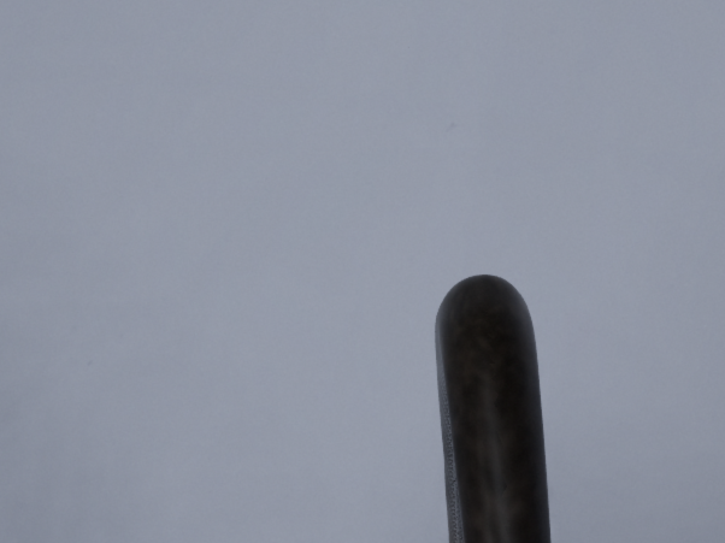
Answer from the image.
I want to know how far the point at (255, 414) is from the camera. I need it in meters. From the lens, the point at (255, 414) is about 0.379 m away.
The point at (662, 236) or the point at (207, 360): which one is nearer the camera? In the depth comparison of the point at (662, 236) and the point at (207, 360), the closer one is the point at (662, 236).
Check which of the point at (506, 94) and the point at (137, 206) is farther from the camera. Of the point at (506, 94) and the point at (137, 206), the more distant from the viewpoint is the point at (137, 206).
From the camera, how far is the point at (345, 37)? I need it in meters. Relative to the camera, the point at (345, 37) sits at a depth of 0.433 m.
